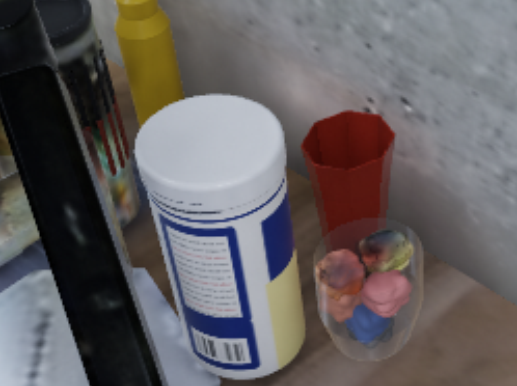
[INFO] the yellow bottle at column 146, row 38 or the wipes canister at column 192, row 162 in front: The wipes canister
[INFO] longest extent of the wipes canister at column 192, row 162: 0.242 m
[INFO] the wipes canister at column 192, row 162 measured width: 0.104 m
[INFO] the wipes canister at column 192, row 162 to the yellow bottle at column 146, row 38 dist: 0.309 m
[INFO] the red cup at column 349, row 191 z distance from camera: 0.852 m
